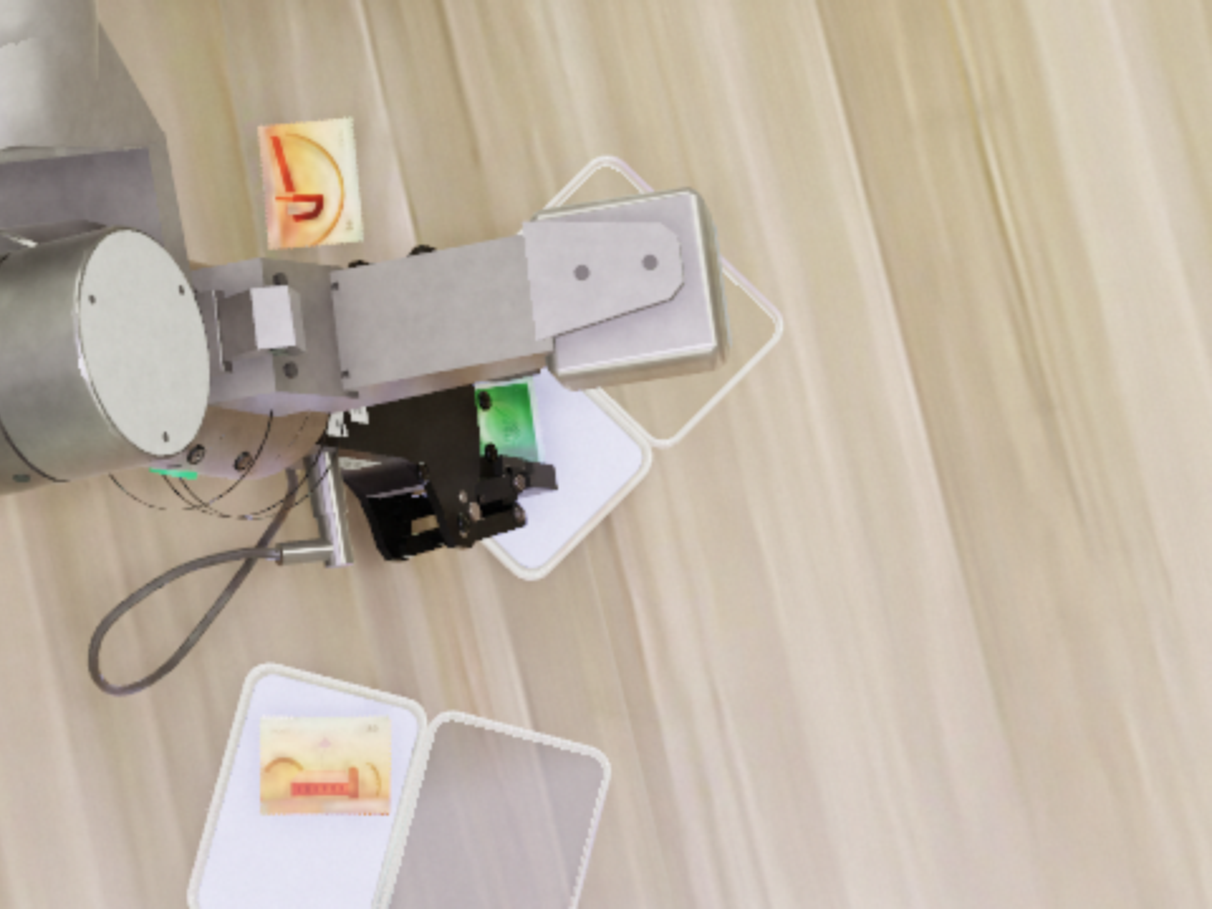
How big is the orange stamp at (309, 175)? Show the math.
Real span ≈ 3.9 cm
Edge pixels: (305, 124), (316, 244)
Span in pixels = √((316 − 305)² + (244 − 124)²) = 121 px
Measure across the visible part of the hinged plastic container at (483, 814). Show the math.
Real span ≈ 11.7 cm
Edge pixels: (217, 782), (590, 864)
Span in pixels = √((590 − 217)² + (864 − 782)²) = 382 px
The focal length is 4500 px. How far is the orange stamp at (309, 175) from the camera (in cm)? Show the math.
Depth = focal length × real span ÷ span in pixels = 4500 × 3.9 ÷ 121 = 145.0 cm
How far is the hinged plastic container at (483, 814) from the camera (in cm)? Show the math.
Depth = focal length × real span ÷ span in pixels = 4500 × 11.7 ÷ 382 = 137.8 cm
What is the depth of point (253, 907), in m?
1.37
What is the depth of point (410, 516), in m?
1.32
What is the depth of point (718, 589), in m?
1.39
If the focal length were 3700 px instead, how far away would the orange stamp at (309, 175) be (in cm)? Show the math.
Depth = focal length × real span ÷ span in pixels = 3700 × 3.9 ÷ 121 = 119.3 cm
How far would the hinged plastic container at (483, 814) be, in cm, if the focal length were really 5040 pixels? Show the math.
Depth = focal length × real span ÷ span in pixels = 5040 × 11.7 ÷ 382 = 154.4 cm
